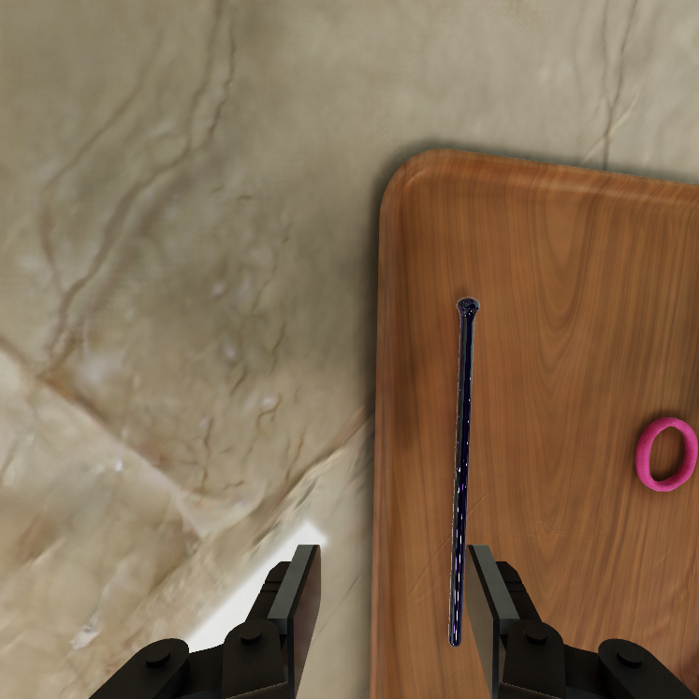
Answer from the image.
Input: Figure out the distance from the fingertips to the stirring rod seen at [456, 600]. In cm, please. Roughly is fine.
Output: 8
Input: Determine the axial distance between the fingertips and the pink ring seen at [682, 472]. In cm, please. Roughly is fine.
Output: 10
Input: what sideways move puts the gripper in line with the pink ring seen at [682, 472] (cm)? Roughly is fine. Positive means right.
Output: 16
